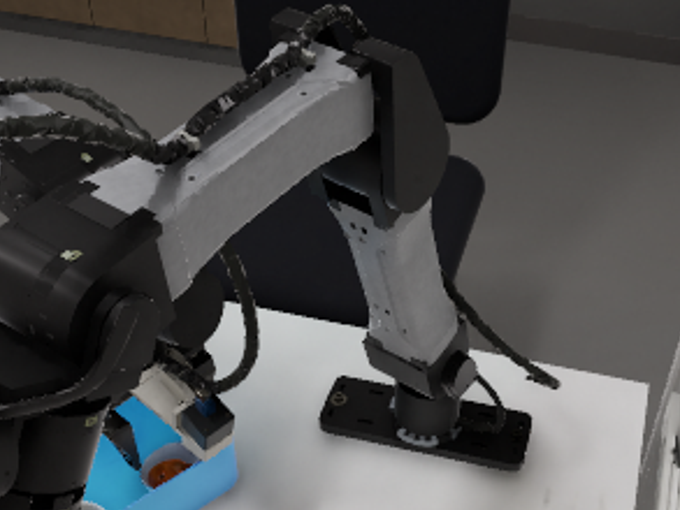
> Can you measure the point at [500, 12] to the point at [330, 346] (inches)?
32 inches.
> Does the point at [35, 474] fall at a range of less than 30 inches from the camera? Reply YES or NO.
YES.
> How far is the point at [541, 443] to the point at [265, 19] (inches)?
42 inches.
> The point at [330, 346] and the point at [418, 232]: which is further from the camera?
The point at [330, 346].
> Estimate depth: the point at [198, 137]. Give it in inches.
22 inches.
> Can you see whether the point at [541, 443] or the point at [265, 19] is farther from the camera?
The point at [265, 19].
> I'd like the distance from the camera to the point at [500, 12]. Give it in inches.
66 inches.
